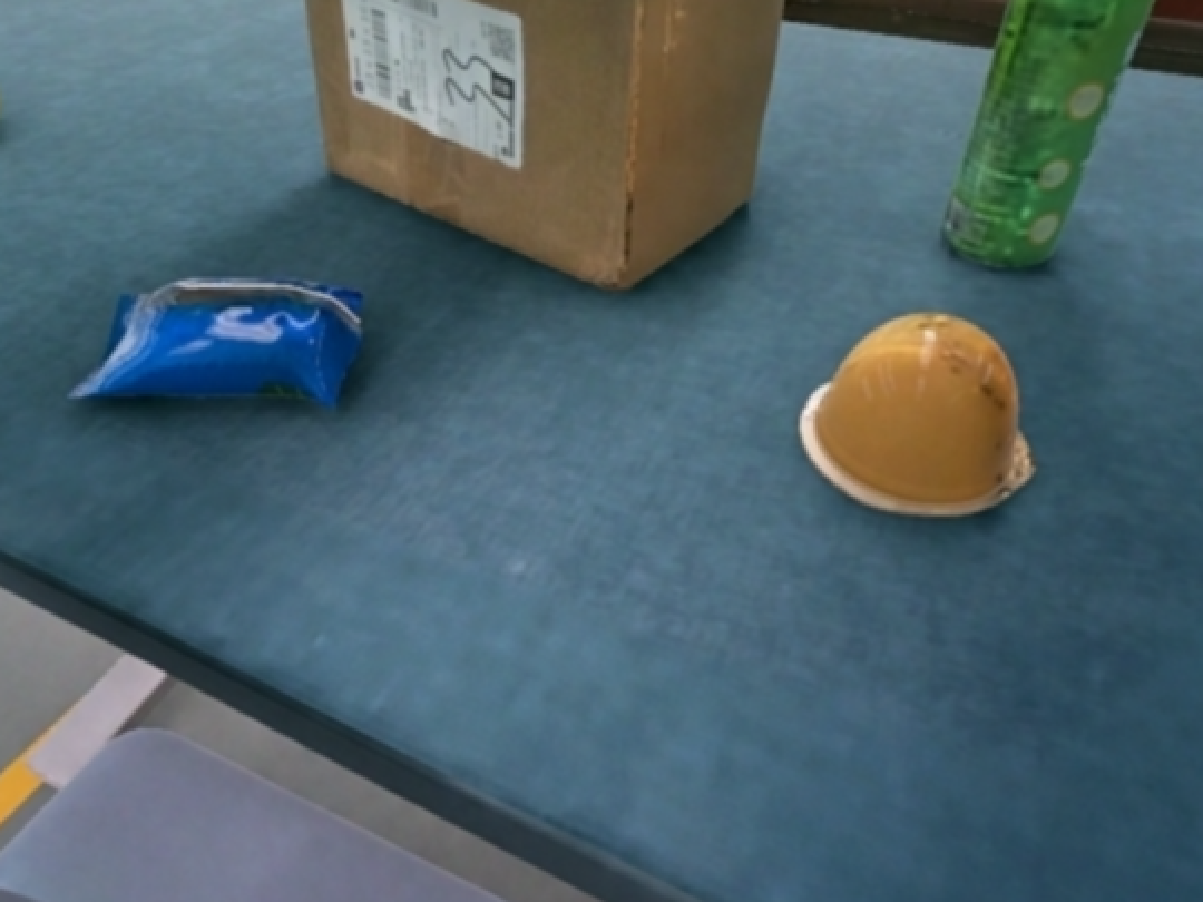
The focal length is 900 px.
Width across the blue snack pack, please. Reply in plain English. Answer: Measured across, the blue snack pack comes to 2 inches.
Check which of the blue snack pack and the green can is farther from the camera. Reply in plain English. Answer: Between the green can and the blue snack pack, the one that lies farther from the camera is the green can.
